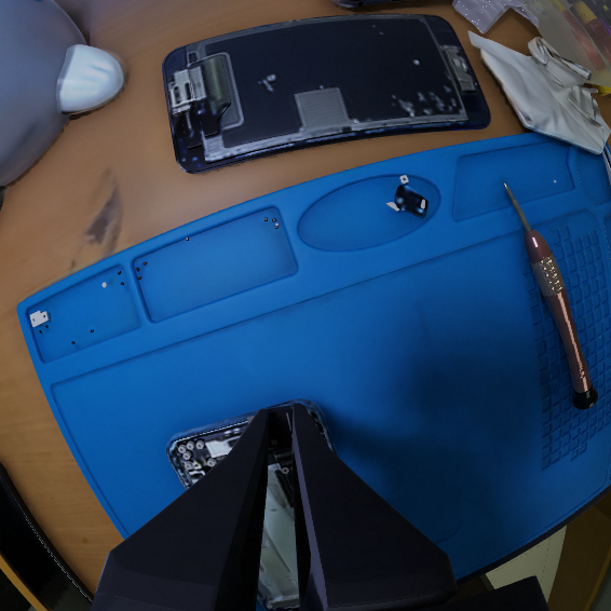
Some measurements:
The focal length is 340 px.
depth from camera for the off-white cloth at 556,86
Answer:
Depth: 112 mm.
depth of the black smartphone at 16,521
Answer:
It's 120 mm away.
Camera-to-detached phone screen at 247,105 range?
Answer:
That's 112 mm.
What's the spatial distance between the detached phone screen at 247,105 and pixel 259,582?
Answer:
221 mm
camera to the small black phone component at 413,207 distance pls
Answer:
The depth is 119 mm.
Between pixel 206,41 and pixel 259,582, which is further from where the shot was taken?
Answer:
Pixel 259,582 is the more distant one.
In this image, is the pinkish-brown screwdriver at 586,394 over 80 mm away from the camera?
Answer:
Yes.
